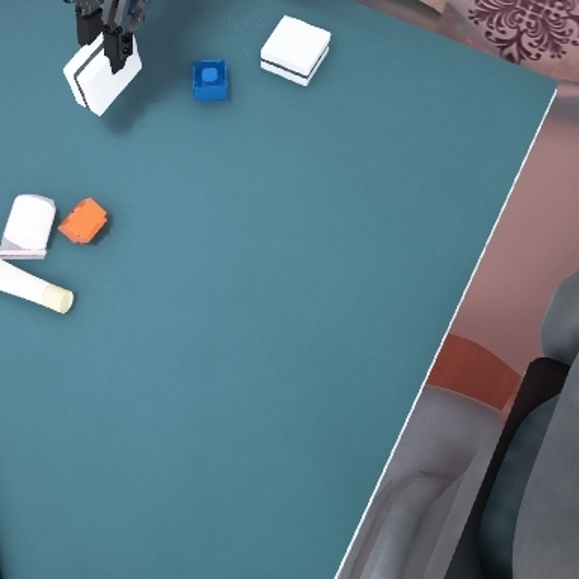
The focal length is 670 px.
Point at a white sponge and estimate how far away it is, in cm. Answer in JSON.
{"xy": [91, 82], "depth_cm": 51.9}
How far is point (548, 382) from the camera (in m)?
0.37
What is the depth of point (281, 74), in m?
0.65
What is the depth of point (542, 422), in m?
0.32
